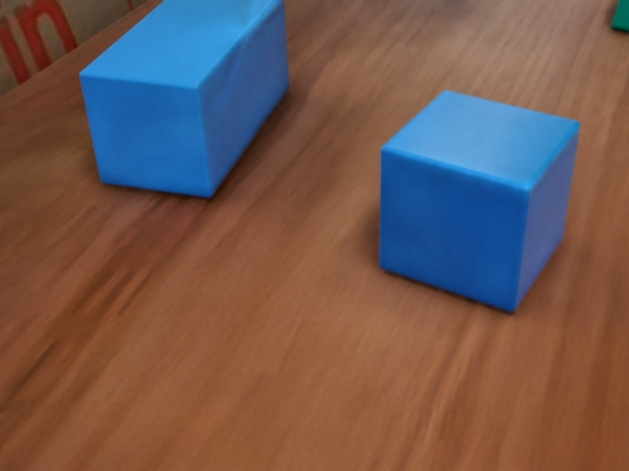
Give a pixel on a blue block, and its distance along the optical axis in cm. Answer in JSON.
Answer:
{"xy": [155, 76], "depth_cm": 20.2}

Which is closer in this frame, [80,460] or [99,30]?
[80,460]

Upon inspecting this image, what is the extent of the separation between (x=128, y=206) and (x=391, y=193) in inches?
2.69

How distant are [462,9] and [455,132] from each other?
145mm

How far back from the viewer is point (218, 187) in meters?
0.22

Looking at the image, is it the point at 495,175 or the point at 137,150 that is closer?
the point at 495,175

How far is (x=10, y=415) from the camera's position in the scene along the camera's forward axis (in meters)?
0.16

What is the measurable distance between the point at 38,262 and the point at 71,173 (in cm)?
3.7

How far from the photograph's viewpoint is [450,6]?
1.023 ft

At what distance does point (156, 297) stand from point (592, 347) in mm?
85

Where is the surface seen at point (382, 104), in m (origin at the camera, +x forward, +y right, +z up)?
(0.253, 0.019, 0.036)

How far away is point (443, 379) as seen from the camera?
0.16 meters

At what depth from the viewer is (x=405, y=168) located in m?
0.17

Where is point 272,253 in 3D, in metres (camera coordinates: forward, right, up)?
(0.198, -0.009, -0.004)

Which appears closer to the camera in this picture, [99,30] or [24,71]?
[24,71]

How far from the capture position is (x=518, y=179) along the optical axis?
16.3cm

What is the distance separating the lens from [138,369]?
16.9 centimetres

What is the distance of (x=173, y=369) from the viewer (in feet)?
0.55

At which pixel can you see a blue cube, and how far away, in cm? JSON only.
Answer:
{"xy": [512, 183], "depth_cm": 16.2}
